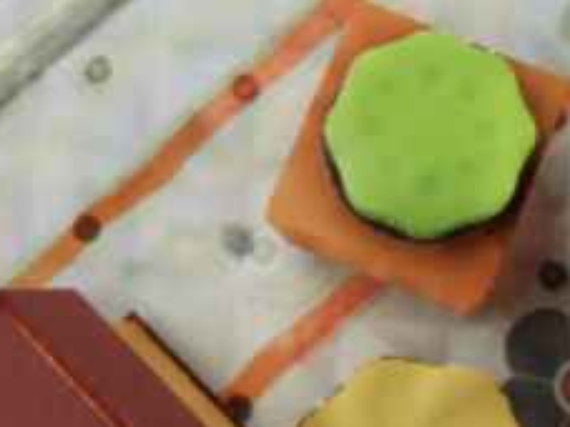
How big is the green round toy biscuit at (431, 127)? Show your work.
Real size ≈ 4.4 cm
Edges: (389, 223), (469, 43)
Apparent size = √((469 − 389)² + (223 − 43)²) = 197 px
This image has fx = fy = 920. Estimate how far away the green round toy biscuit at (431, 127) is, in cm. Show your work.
Distance = focal length × real size / apparent size = 920 × 4.4 / 197 = 20.5 cm
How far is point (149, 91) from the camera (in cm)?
28.4
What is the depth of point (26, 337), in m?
0.173
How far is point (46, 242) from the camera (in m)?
0.278
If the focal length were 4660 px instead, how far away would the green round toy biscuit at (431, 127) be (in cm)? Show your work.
Distance = focal length × real size / apparent size = 4660 × 4.4 / 197 = 104.1 cm
